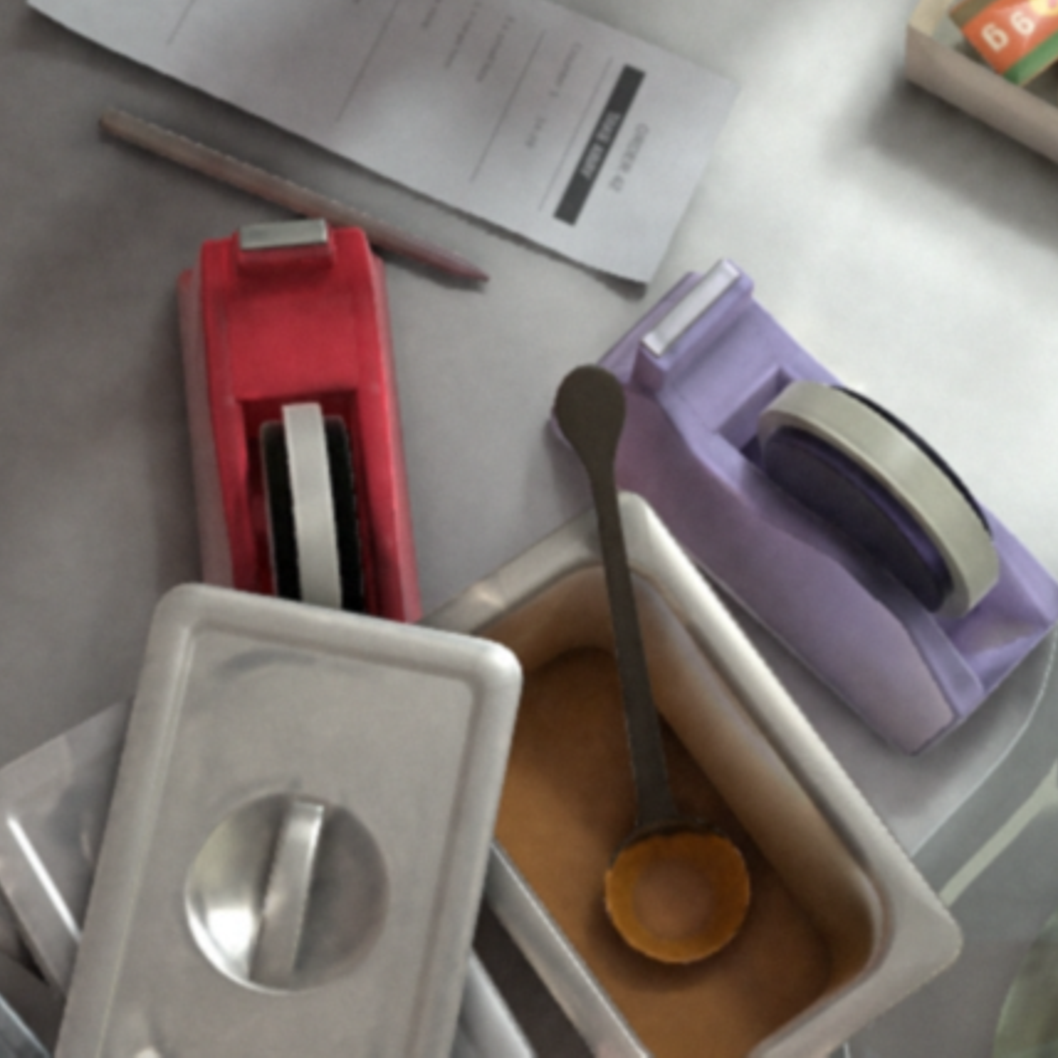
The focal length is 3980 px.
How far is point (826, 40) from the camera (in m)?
1.377
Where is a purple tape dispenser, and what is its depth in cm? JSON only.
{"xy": [718, 379], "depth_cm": 127.3}
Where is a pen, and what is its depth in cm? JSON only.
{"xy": [391, 236], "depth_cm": 133.4}
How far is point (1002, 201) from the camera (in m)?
1.365
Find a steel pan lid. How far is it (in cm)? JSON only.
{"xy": [334, 787], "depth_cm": 117.4}
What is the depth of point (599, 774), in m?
1.273
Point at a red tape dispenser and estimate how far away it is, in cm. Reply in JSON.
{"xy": [260, 305], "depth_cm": 127.0}
